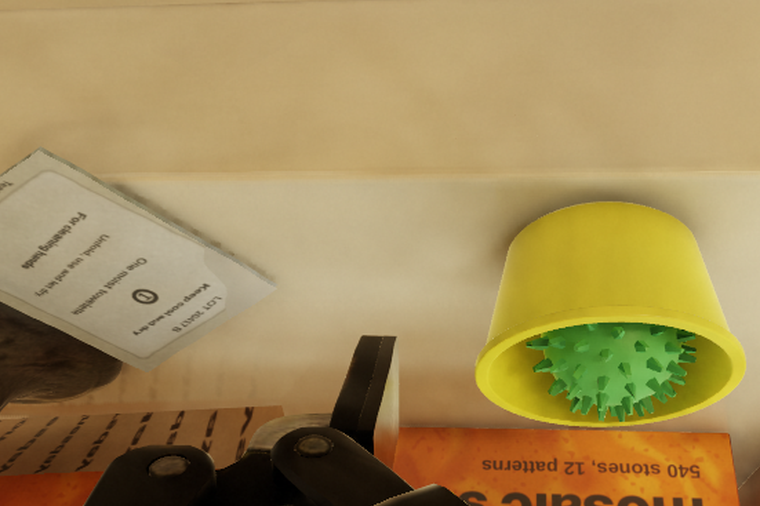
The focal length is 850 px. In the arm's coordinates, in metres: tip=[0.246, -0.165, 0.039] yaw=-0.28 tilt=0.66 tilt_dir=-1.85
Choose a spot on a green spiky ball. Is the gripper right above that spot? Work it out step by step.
Green spiky ball: pixel (608, 381)
Going straight down, the gripper lands at: (600, 215)
Error right in the picture ≈ 0.002 m
Error up in the picture ≈ -0.016 m
Picture right, in the arm's axes = (cos(yaw), sin(yaw)) = (cos(-0.28), sin(-0.28)) = (0.961, -0.276)
Picture up, in the arm's axes = (-sin(yaw), cos(yaw)) = (0.276, 0.961)
Move = error right · picture right + error up · picture up = 0.002 · (0.961, -0.276) + (-0.016) · (0.276, 0.961) = (-0.002, -0.016) m
New position = tip + move = (0.246, -0.165) + (-0.002, -0.016) = (0.244, -0.181) m
Length of the move = √((-0.002)² + (-0.016)²) = 0.016 m
Lined up (within 0.02 m)? 0.016 < 0.02, so yes
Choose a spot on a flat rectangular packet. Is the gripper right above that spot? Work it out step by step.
Flat rectangular packet: pixel (17, 241)
Going straight down, the gripper lands at: (600, 215)
Error right in the picture ≈ -0.140 m
Error up in the picture ≈ -0.013 m
Picture right, in the arm's axes = (cos(yaw), sin(yaw)) = (cos(-0.28), sin(-0.28)) = (0.961, -0.276)
Picture up, in the arm's axes = (-sin(yaw), cos(yaw)) = (0.276, 0.961)
Move = error right · picture right + error up · picture up = -0.140 · (0.961, -0.276) + (-0.013) · (0.276, 0.961) = (-0.138, 0.026) m
New position = tip + move = (0.246, -0.165) + (-0.138, 0.026) = (0.108, -0.139) m
Length of the move = √((-0.138)² + 0.026²) = 0.140 m
Lined up (within 0.02 m)? 0.140 ≥ 0.02, so no
